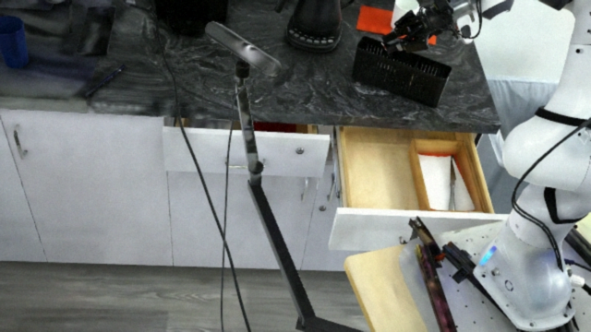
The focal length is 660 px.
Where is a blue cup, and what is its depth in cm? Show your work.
Position in the image: (12, 41)
Endpoints: (9, 15), (16, 68)
Size in pixels = sqrt((16 - 9)^2 + (68 - 15)^2) = 53 px
True size ≈ 13.4 cm
Distance from the camera = focal length * true size / size in pixels = 660 * 13.4 / 53 = 166.9 cm
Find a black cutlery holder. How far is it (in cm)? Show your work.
Position in the image: (417, 80)
Endpoints: (354, 55), (445, 88)
Size in pixels = sqrt((445 - 354)^2 + (88 - 55)^2) = 97 px
True size ≈ 25.7 cm
Distance from the camera = focal length * true size / size in pixels = 660 * 25.7 / 97 = 174.9 cm
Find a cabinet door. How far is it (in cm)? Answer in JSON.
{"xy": [108, 193], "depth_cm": 198.3}
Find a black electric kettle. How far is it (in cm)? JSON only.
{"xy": [311, 21], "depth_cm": 188.8}
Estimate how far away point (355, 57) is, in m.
1.801
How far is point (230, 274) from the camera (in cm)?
239.5
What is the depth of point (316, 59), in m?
1.896
